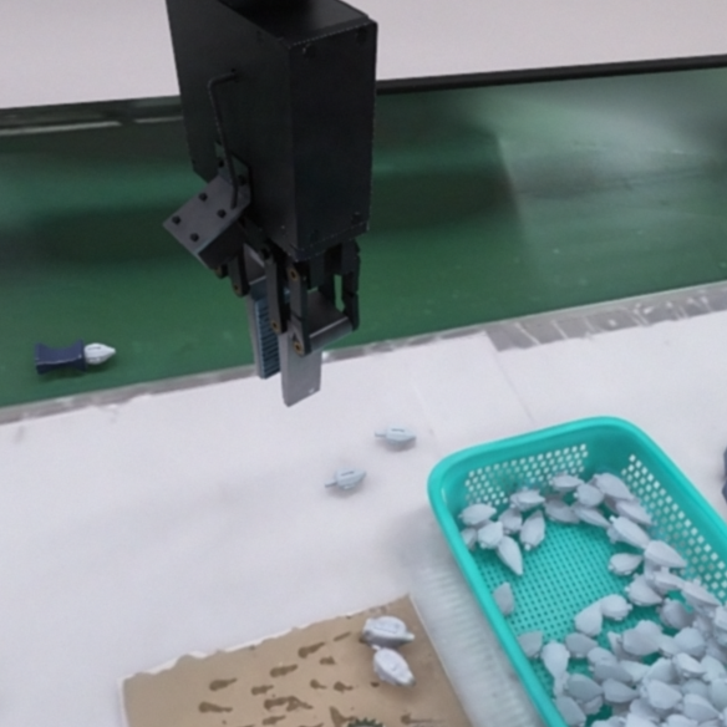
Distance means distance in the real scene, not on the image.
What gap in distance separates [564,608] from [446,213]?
0.42 meters

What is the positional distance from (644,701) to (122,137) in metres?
0.71

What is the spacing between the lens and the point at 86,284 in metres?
0.64

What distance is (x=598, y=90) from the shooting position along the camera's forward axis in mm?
966

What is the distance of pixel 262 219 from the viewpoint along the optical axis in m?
0.34

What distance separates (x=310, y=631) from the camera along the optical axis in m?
0.42

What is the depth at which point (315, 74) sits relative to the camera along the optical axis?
0.922 feet

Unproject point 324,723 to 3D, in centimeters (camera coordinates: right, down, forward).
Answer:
(-2.0, 18.8, 38.7)

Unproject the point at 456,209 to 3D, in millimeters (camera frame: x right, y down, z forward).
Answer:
(92, -151, 752)

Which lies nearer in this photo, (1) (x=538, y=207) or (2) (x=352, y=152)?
(2) (x=352, y=152)

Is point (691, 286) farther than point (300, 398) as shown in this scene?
Yes

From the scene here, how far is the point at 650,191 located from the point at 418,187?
9.72 inches

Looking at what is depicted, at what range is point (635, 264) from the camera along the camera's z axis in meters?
0.70

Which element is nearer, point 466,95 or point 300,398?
point 300,398

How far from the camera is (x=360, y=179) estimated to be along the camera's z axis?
0.33m

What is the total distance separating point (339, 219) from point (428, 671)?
249mm

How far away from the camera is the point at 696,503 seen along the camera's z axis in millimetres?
442
